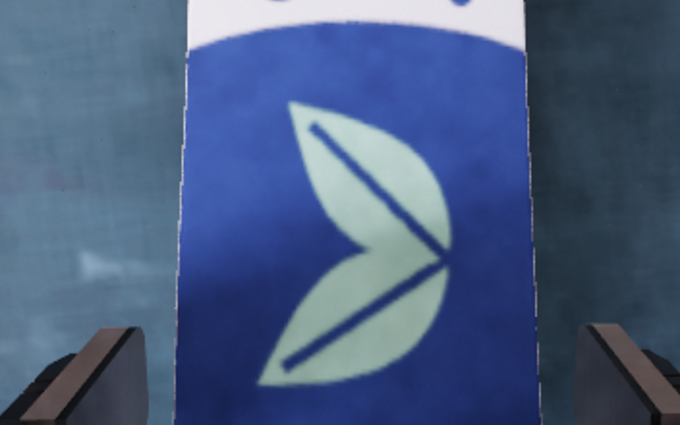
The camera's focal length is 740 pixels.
Find the distance between the spot at [308, 393] and the camera. Give it in centimetres. Number only.
Answer:
10.9
What is the depth value of the spot at [483, 279]? Give it in centimetres. Number only.
Answer:
11.1
What's the depth of the spot at [255, 157] in this frame? Give it in centimetres. Number only.
Answer:
11.3
which is nearer, the spot at [136, 389] or the spot at [198, 294]
Answer:
spot at [198, 294]
